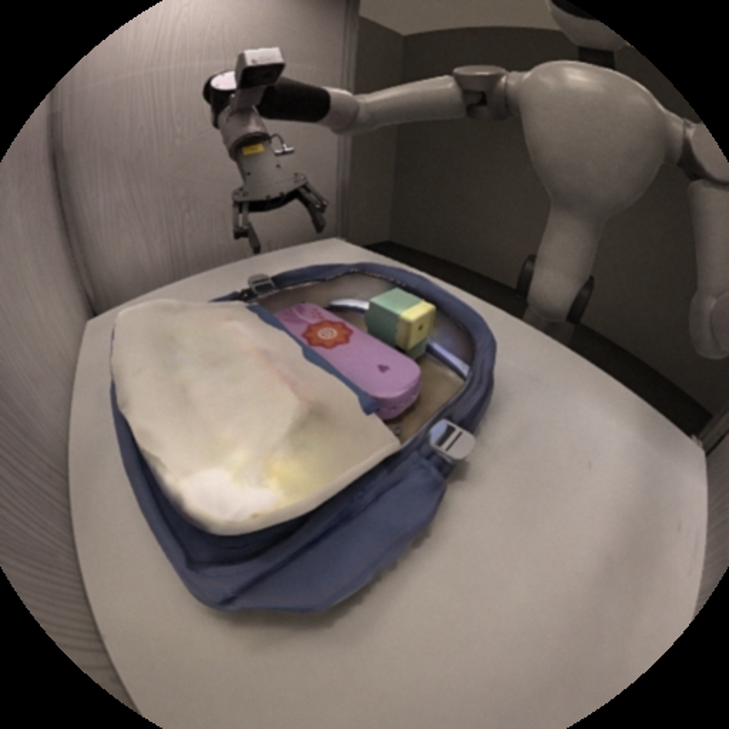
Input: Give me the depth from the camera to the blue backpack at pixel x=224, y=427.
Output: It's roughly 16.9cm from the lens.
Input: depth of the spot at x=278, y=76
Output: 16.6cm from the camera.
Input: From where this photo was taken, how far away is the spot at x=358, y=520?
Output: I'd say 17.6cm.
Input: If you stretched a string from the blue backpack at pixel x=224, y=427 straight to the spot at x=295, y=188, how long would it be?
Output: The distance is about 26.0cm.
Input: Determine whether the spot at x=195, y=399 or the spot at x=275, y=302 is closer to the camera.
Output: I'd say the spot at x=195, y=399.
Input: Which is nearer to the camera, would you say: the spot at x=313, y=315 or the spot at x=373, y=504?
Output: That would be the spot at x=373, y=504.
